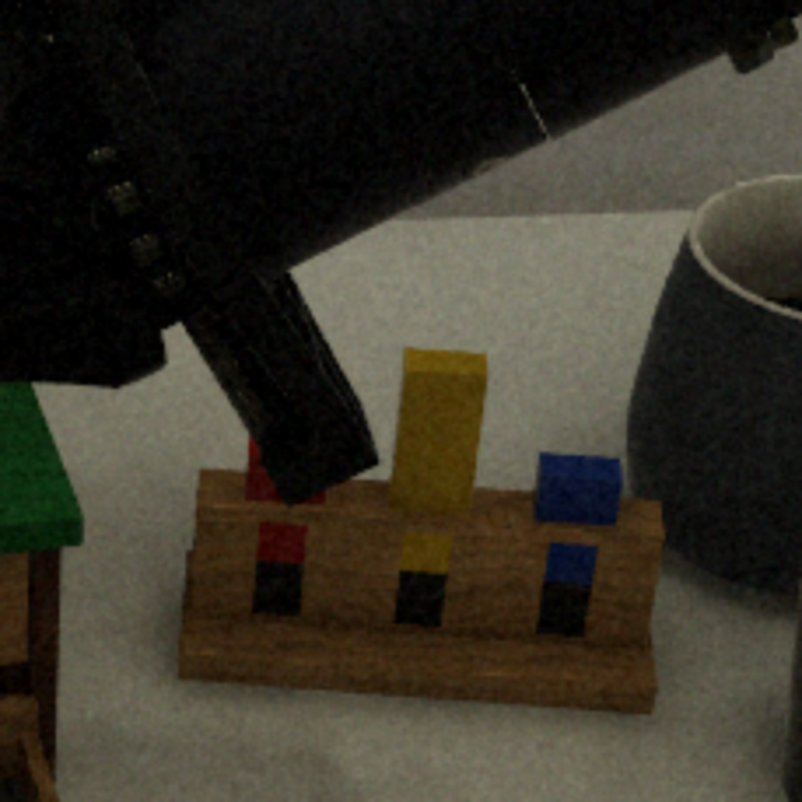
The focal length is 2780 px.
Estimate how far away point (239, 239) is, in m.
0.455
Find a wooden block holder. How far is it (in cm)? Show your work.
Location: (492, 586)
Endpoints: (196, 506), (664, 541)
Size in the image = √((664 − 196)² + (541 − 506)²) = 469 px
Real size ≈ 11.6 cm
Depth = focal length × real size / size in the image = 2780 × 11.6 / 469 = 68.8 cm
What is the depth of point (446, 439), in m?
0.680
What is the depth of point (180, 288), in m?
0.471
